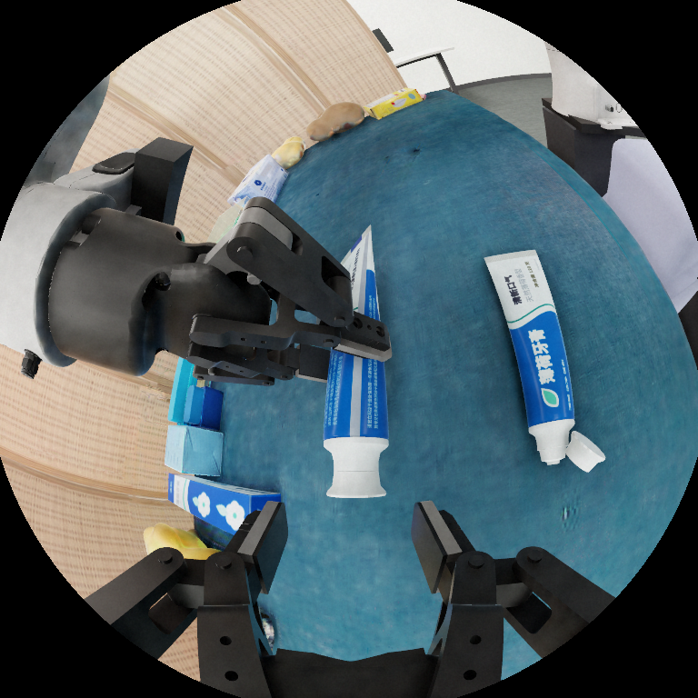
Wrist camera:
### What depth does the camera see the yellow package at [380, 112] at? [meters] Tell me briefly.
Maybe 0.51 meters.

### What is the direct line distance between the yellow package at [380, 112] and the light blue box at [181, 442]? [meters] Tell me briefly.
About 0.94 meters, straight-line.

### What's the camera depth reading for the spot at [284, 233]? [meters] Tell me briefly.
Close to 0.08 meters.

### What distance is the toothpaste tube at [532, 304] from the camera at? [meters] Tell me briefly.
Around 0.17 meters.

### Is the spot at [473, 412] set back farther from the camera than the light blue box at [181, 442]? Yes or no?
no

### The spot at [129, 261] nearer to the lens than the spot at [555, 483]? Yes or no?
yes

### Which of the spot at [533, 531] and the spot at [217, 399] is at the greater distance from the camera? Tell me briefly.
The spot at [217, 399] sits farther back.

